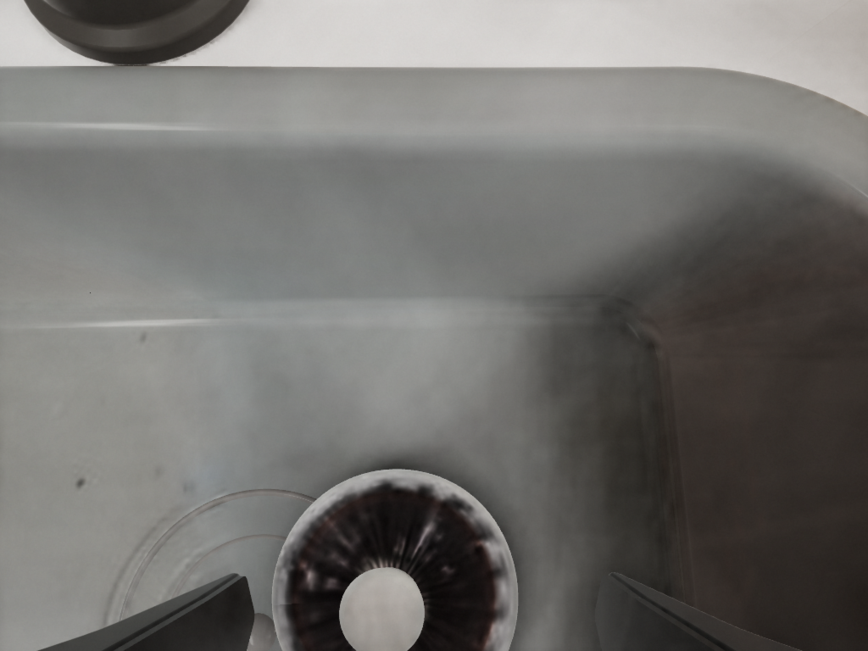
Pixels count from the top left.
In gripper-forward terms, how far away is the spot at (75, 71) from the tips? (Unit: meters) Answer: 0.026
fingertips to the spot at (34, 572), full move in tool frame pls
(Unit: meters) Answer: left by 0.084; down by 0.019; forward by 0.019
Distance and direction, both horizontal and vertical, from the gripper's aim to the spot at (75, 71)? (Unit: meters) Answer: left by 0.049; up by 0.081
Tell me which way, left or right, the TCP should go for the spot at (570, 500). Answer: right
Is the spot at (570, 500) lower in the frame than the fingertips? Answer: no
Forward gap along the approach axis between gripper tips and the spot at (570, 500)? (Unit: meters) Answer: 0.029
